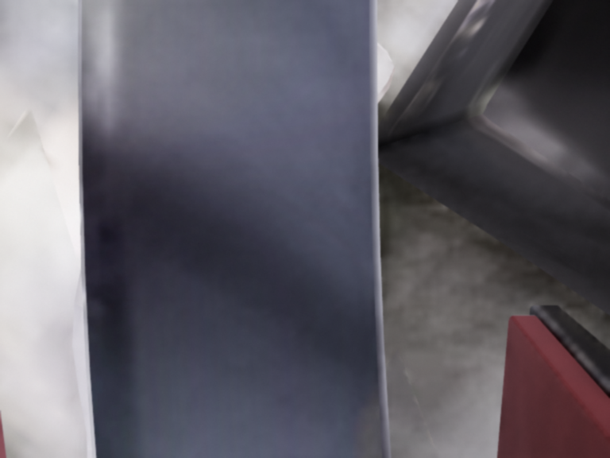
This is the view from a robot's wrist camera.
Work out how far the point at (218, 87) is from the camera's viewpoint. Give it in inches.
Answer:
4.1 inches.
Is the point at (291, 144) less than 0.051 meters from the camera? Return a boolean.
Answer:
false
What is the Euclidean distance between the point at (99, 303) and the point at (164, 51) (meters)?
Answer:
They're about 0.042 meters apart.
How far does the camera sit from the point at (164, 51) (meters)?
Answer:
Close to 0.104 meters.
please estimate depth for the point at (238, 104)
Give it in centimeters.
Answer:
It's about 10.5 centimeters away.
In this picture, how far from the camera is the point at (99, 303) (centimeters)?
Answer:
10.6 centimeters or so.
